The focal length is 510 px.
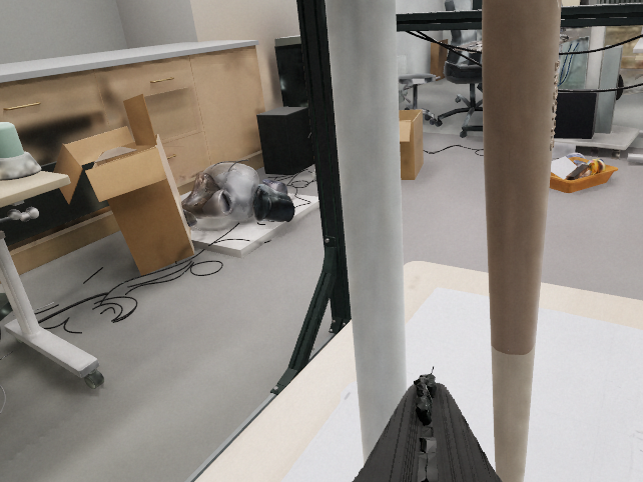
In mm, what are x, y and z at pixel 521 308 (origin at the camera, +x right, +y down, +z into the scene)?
(57, 19, 137)

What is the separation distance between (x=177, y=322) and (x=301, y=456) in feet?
5.09

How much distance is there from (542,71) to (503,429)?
112mm

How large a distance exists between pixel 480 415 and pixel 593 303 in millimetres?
308

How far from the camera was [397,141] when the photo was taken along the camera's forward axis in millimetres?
147

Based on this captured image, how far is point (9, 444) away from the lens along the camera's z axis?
1517 mm

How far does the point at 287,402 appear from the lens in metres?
0.60

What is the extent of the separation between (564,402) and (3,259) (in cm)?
173.4

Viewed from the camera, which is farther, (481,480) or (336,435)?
(336,435)

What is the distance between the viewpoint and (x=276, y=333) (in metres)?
1.83

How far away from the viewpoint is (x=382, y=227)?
0.504ft

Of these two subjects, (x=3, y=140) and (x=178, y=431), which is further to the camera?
(x=3, y=140)

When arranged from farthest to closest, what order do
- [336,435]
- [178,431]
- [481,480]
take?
1. [178,431]
2. [336,435]
3. [481,480]

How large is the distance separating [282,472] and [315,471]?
4.6cm

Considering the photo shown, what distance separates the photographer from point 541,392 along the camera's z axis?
1.739ft

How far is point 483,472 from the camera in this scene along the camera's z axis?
58 mm

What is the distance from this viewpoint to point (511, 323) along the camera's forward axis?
140 mm

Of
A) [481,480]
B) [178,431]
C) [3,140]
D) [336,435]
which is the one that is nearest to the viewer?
[481,480]

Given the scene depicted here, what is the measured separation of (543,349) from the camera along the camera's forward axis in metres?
0.59

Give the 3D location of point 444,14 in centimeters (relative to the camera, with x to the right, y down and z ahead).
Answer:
(29.8, -53.4, 116.9)

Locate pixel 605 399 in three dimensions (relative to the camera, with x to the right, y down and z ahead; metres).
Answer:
(0.306, 0.170, 0.506)

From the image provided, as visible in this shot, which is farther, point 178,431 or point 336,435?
point 178,431

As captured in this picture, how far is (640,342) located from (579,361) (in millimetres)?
92
